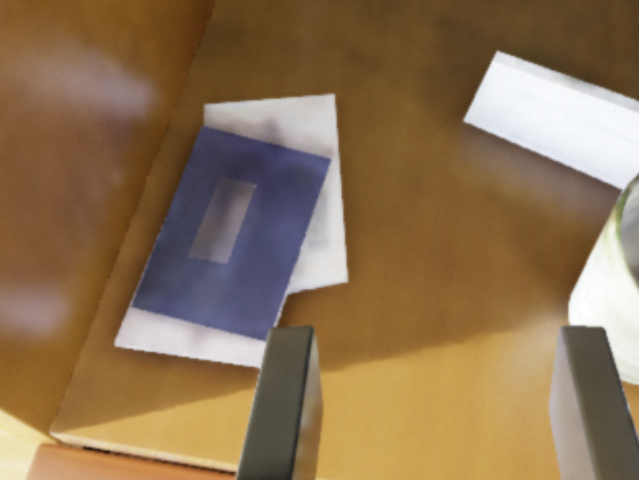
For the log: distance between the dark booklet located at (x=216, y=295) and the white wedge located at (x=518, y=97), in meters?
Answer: around 0.146 meters
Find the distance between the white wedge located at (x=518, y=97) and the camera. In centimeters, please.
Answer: around 29.3 centimeters
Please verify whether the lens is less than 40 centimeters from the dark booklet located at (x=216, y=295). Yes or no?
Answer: yes
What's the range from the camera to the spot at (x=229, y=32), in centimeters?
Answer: around 33.0 centimeters
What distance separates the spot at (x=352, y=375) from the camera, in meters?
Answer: around 0.269 meters
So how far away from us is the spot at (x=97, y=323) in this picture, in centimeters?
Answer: around 27.6 centimeters
